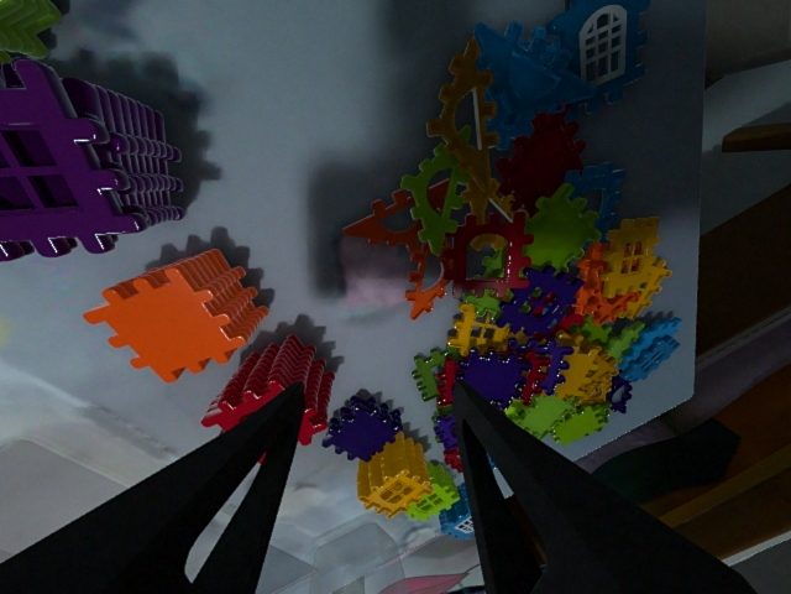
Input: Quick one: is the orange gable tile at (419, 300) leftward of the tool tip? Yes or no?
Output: no
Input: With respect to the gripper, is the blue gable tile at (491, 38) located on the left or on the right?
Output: right
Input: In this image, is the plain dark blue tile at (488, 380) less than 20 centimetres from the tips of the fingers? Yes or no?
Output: yes
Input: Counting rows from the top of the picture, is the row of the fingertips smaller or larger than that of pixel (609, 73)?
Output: larger
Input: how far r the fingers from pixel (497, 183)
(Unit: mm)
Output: about 138 millimetres
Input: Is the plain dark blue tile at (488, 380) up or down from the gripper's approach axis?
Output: down
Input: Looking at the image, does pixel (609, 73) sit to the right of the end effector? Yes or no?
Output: yes
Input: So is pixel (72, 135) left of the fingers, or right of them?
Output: left
